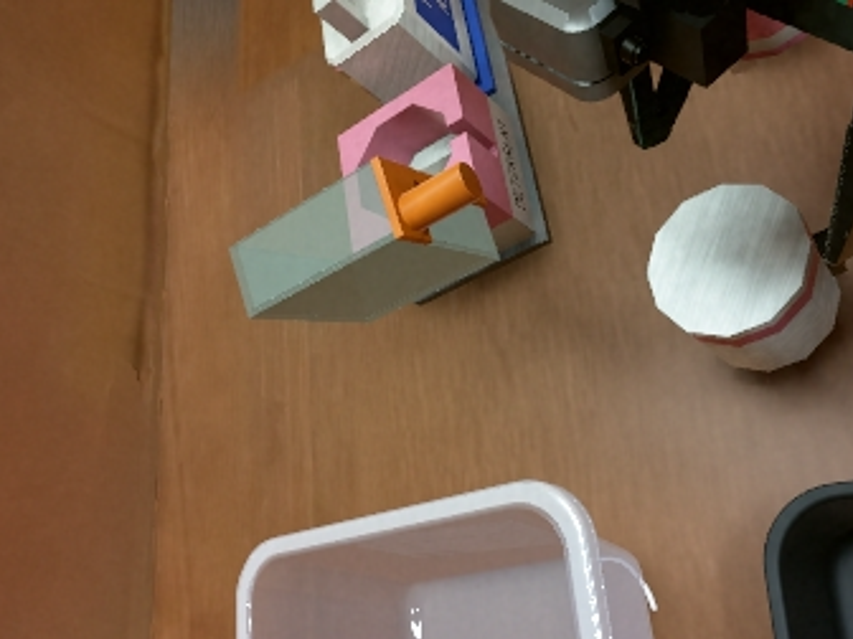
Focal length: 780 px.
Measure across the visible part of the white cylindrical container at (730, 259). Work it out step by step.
Actual size ~ 8.2 cm
Edge pixels: (672, 215), (827, 334)
Apparent size = sqrt((827 - 672)**2 + (334 - 215)**2) = 195 px
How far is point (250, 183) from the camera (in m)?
0.609
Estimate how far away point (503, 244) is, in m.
0.442
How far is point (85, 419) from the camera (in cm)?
55.9
